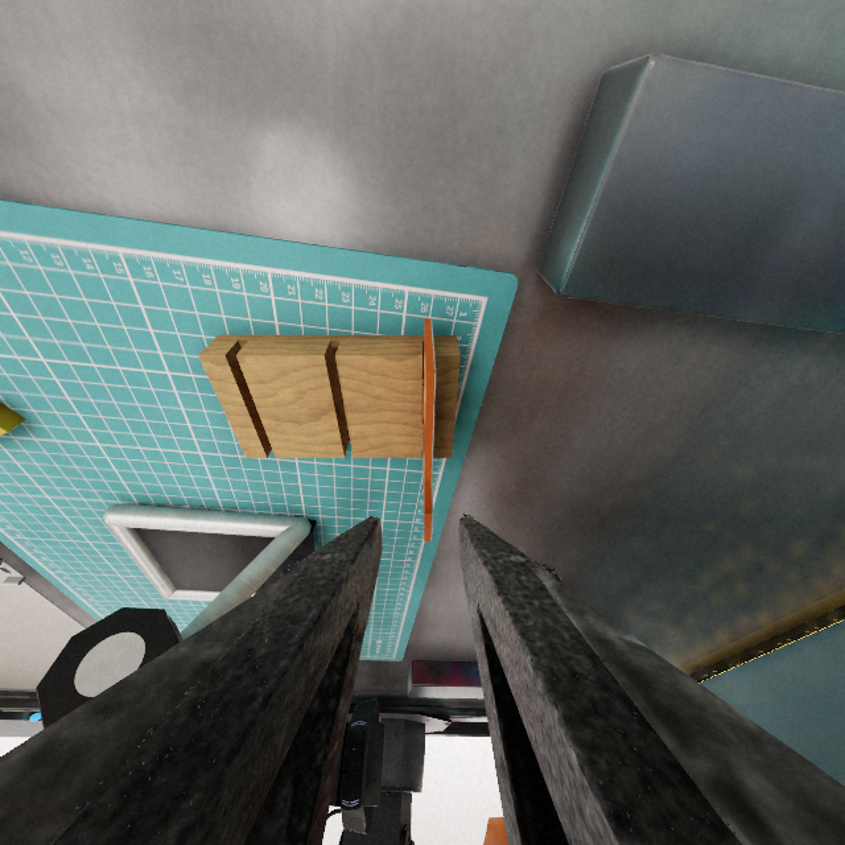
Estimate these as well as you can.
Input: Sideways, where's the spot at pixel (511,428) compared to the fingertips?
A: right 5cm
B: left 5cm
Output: A
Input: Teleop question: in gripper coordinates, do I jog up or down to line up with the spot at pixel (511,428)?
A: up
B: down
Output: B
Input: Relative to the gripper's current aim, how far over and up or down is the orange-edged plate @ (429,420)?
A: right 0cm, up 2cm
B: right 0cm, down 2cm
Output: A
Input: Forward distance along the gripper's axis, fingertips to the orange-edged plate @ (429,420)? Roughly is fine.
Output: 2cm
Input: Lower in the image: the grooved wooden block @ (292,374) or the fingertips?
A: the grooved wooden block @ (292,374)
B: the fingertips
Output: B
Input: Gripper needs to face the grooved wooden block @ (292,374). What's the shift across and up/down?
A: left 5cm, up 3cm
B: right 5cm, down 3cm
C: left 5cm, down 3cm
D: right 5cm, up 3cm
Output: A
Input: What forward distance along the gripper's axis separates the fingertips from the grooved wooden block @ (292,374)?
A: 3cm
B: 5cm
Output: B
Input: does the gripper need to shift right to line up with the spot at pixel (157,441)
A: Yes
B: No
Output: B
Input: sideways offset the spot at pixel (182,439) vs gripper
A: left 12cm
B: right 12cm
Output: A
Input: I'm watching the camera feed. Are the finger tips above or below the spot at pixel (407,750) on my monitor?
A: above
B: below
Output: A
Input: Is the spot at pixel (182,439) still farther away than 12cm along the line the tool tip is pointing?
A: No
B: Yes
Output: A
